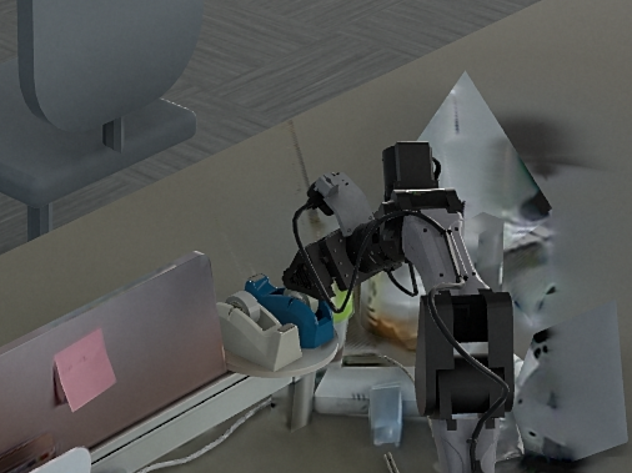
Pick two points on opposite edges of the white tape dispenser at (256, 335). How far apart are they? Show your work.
Real size ≈ 6.5 cm
Opposite edges: (246, 359), (268, 311)
Apparent size = √((268 − 246)² + (359 − 311)²) = 53 px
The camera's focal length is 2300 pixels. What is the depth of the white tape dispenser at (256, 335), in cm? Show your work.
Depth = focal length × real size ÷ apparent size = 2300 × 6.5 ÷ 53 = 282.1 cm
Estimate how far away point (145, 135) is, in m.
4.31
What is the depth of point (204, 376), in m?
2.77
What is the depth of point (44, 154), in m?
4.24
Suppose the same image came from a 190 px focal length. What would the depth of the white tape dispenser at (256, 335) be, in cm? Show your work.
Depth = focal length × real size ÷ apparent size = 190 × 6.5 ÷ 53 = 23.3 cm
